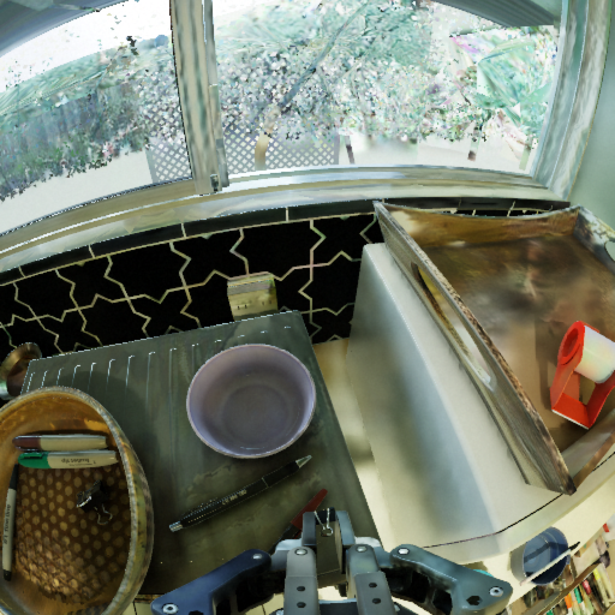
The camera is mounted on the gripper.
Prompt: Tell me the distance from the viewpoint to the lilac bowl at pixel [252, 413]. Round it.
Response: 0.29 m

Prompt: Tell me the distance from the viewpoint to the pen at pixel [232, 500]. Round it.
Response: 0.22 m

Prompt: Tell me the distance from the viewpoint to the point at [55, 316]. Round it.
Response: 0.45 m

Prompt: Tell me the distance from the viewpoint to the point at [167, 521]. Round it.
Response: 0.21 m

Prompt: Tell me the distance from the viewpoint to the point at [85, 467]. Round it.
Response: 0.23 m

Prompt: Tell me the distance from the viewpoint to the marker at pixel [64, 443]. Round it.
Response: 0.23 m

